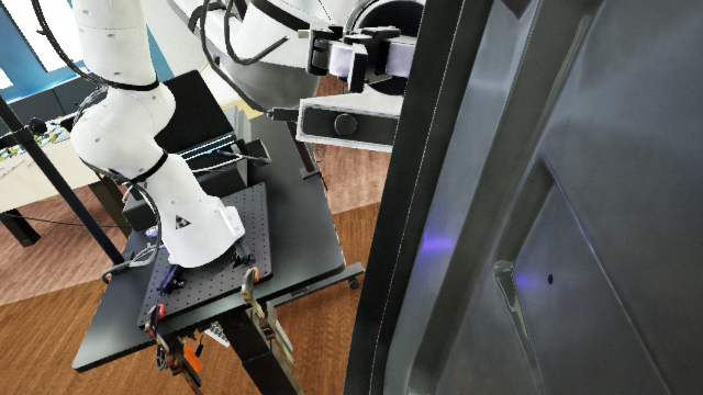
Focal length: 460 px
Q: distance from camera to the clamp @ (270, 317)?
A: ~95.2 cm
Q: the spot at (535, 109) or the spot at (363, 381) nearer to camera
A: the spot at (535, 109)
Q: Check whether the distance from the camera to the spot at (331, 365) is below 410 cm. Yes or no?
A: yes
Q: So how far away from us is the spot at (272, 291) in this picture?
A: ~93.2 cm
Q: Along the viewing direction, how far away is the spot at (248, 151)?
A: ~134.5 cm
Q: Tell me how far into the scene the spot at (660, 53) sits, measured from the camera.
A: ~11.7 cm
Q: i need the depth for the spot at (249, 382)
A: ~182.5 cm
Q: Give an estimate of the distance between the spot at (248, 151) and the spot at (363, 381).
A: ~106.4 cm
